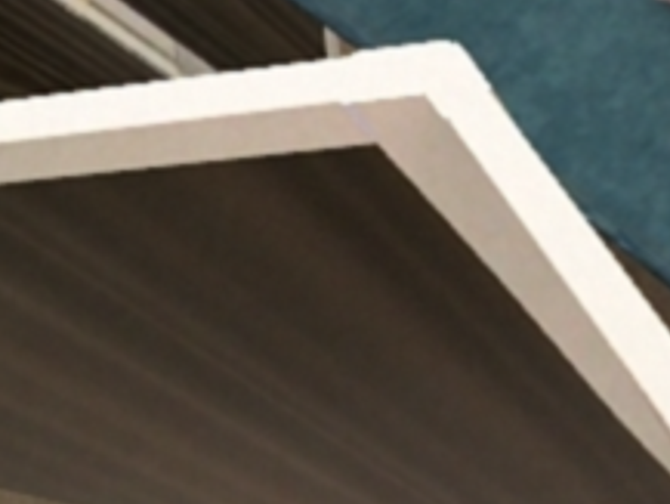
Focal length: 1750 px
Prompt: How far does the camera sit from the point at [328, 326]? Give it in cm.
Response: 77

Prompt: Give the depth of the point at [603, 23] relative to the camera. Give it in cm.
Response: 162

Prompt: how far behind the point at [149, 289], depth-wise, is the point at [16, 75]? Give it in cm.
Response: 76

